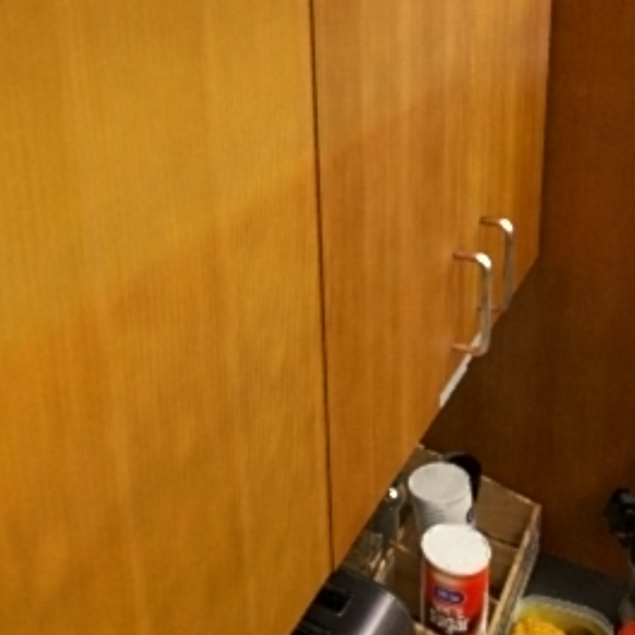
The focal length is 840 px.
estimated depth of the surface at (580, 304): 1136 millimetres
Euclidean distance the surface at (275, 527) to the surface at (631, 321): 709 millimetres
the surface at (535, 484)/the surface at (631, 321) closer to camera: The surface at (631, 321)
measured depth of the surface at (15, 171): 291 millimetres
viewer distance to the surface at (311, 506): 602 millimetres
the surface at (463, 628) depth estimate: 1092 millimetres
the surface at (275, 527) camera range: 556 millimetres
